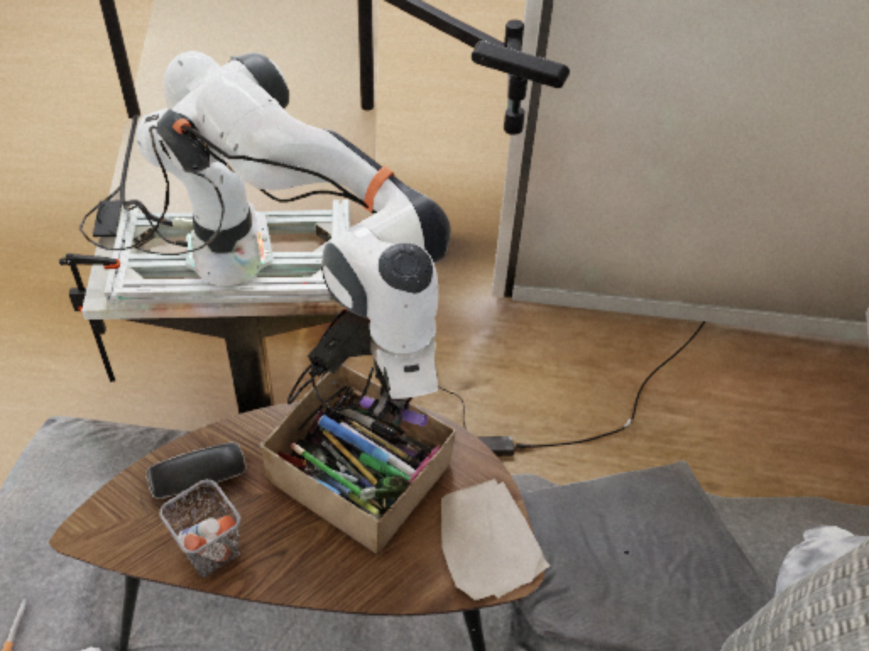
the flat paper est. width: 0.14 m
